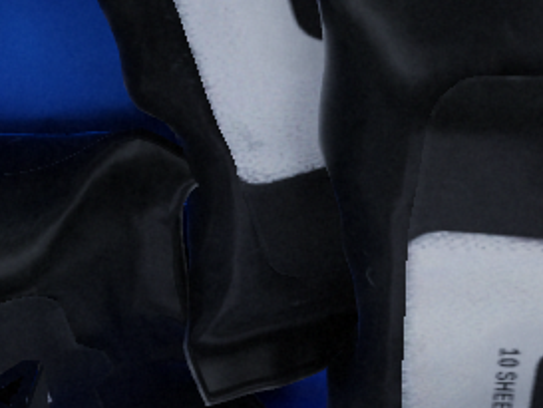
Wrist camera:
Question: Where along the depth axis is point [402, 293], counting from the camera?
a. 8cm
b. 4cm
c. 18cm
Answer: c

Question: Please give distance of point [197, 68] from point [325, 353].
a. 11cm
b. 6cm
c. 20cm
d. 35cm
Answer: b

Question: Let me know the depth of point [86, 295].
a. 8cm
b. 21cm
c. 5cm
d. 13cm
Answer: b

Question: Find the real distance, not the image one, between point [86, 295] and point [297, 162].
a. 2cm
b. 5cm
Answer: b

